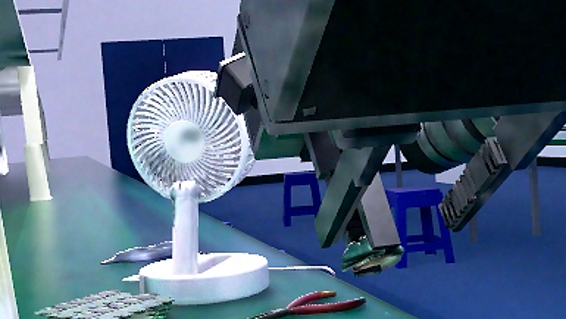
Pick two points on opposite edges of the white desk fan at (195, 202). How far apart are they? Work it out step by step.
Physical size ≈ 26.0 cm
Edge pixels: (195, 70), (195, 304)
Size in pixels = 304 − 70 = 234 px
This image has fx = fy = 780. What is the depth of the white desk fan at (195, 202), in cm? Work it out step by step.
Depth = focal length × physical size / size in pixels = 780 × 26.0 / 234 = 86.7 cm
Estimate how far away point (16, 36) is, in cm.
176.0
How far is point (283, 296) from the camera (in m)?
0.881
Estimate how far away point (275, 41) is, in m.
0.201
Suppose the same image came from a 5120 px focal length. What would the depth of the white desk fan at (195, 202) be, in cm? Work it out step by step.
Depth = focal length × physical size / size in pixels = 5120 × 26.0 / 234 = 568.9 cm
